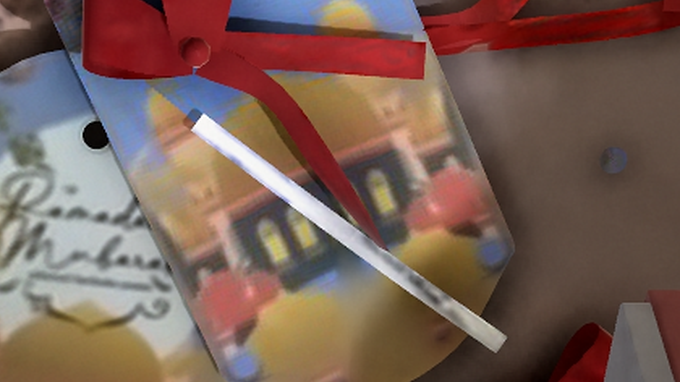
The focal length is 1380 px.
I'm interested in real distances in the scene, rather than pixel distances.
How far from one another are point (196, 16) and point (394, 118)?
0.040 meters

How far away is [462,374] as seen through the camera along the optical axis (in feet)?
0.856

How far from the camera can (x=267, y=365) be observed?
249 millimetres

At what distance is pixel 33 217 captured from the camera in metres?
0.239

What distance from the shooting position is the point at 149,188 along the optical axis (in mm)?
240

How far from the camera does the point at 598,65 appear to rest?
9.77 inches

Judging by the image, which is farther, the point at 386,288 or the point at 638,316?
the point at 386,288

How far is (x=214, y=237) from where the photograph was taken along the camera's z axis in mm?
243

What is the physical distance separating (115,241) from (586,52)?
0.295 feet

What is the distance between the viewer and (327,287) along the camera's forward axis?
0.248 metres

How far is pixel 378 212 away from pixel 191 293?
1.42 inches

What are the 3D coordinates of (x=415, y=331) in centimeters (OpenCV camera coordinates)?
(1.4, 2.5, 25.2)

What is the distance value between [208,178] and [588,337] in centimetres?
7.5

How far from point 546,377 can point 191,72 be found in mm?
90

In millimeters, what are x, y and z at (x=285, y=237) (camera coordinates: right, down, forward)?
(-10, 8, 245)

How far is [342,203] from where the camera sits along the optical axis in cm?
24.1

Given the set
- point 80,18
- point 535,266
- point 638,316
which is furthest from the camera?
point 535,266

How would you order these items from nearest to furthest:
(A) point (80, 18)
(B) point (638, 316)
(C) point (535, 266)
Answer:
(B) point (638, 316)
(A) point (80, 18)
(C) point (535, 266)

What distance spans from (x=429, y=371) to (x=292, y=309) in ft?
0.101

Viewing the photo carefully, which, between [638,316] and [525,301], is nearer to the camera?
[638,316]

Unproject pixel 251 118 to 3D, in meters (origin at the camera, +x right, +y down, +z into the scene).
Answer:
(-0.015, -0.013, 0.240)

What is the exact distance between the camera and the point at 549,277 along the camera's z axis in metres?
0.257

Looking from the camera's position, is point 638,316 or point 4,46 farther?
point 4,46
